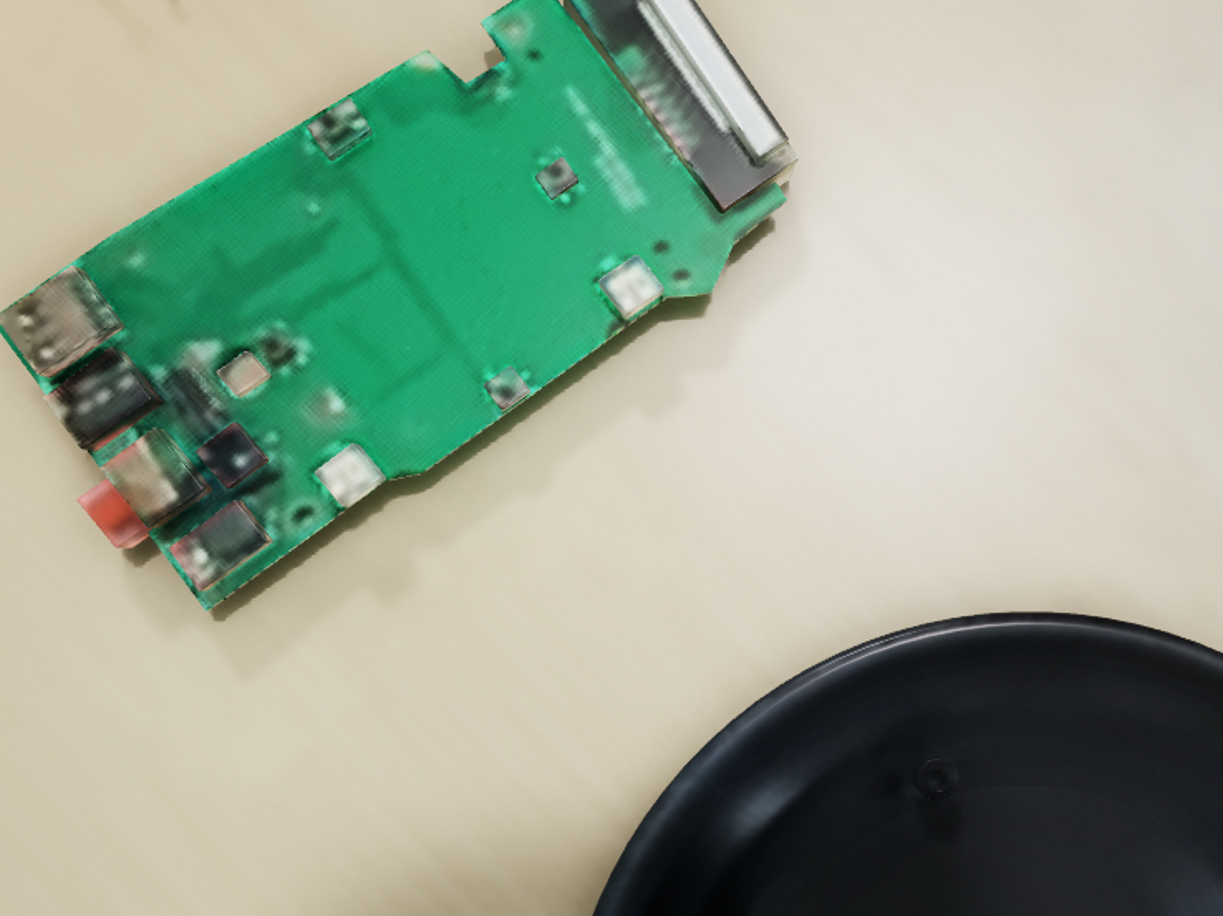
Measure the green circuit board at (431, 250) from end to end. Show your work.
True size ≈ 11.9 cm
Edges: (96, 463), (735, 59)
Apparent size = √((735 − 96)² + (463 − 59)²) = 756 px
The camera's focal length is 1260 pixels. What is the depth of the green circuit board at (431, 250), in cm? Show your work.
Distance from the camera = focal length × true size / apparent size = 1260 × 11.9 / 756 = 19.8 cm
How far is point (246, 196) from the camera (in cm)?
20.1
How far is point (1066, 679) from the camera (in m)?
0.202
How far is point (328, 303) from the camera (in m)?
0.201
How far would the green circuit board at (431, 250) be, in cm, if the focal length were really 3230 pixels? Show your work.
Distance from the camera = focal length × true size / apparent size = 3230 × 11.9 / 756 = 50.8 cm
